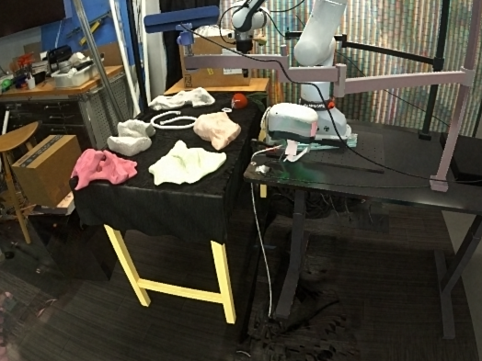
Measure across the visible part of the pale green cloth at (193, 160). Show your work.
Actual size ≈ 25.5 cm
Edges: (154, 164), (226, 158)
Size in the image = √((226 − 154)² + (164 − 158)²) = 72 px
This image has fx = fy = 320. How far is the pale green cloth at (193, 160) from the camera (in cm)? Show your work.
Distance = focal length × actual size / size in the image = 320 × 25.5 / 72 = 113.3 cm
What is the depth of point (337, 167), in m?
1.15
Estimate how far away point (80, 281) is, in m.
1.67
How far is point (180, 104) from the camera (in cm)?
157.7
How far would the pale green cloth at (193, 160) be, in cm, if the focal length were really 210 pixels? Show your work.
Distance = focal length × actual size / size in the image = 210 × 25.5 / 72 = 74.4 cm
